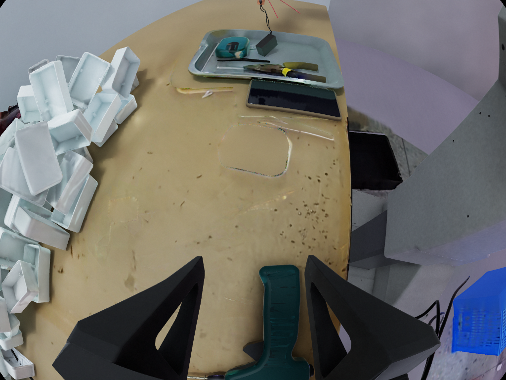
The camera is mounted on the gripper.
The gripper should point straight at the loose white enclosure at <91, 77>. How far must it move in each in-plane direction, in inches?
11.4 to the left; 6.1 up

How far laterally do the gripper fingers have to travel to be aligned with the teal rounded block at <230, 49>, in inches?
2.3 to the left

The gripper tips — how far from the spot at pixel <433, 255>, in inches?
16.9

How much further along its pointing direction must the tool tip go to reach the level of the smartphone at <263, 98>, in inches?
11.0

Left or right of the gripper: the spot at pixel <434, 190>?
right

